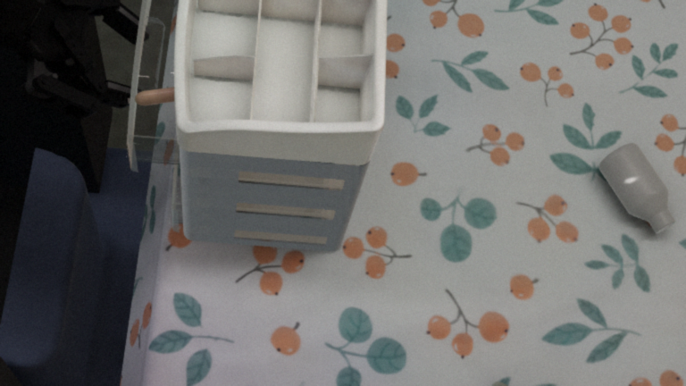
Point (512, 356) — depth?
~93.9 centimeters

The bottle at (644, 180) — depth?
~98.0 centimeters

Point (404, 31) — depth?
~107.1 centimeters

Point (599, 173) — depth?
~102.9 centimeters

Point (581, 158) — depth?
~103.3 centimeters

